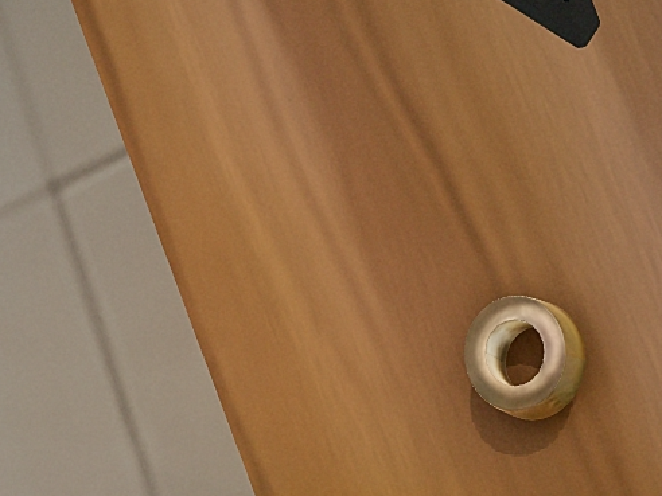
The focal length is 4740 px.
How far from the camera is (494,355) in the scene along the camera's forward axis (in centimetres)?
181.8

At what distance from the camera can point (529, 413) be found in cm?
180.4

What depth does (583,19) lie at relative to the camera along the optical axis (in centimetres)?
152.4

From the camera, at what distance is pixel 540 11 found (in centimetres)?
150.8

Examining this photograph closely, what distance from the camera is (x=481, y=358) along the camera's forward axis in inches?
71.31

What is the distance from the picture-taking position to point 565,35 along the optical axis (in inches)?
59.72

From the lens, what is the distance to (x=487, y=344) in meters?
1.813

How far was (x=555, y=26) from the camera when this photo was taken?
59.59 inches
